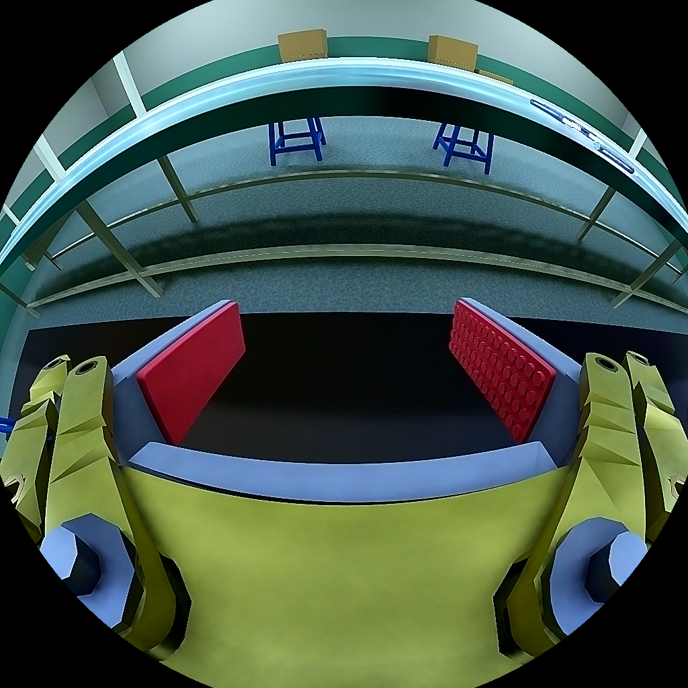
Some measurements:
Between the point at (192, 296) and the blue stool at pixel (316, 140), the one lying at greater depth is the blue stool at pixel (316, 140).
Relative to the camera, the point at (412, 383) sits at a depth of 0.78 metres.
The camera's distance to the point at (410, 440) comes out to 0.71 metres.
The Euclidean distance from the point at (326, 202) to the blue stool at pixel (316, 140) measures 0.59 metres.
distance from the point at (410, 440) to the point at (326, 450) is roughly 0.25 metres
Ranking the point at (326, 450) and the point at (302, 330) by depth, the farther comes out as the point at (302, 330).
